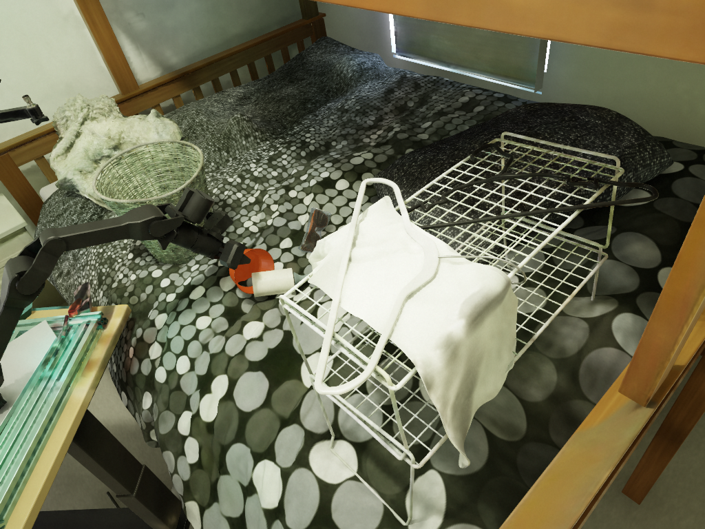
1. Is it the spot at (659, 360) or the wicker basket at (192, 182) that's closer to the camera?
the spot at (659, 360)
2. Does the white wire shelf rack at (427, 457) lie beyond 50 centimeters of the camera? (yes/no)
yes
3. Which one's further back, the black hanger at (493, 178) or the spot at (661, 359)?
the black hanger at (493, 178)
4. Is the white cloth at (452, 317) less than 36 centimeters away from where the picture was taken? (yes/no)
no
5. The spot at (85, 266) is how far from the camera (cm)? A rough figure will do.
151 centimeters
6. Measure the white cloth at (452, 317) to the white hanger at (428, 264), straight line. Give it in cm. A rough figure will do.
10 centimeters
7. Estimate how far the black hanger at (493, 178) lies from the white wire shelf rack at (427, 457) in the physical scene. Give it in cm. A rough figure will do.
46 centimeters
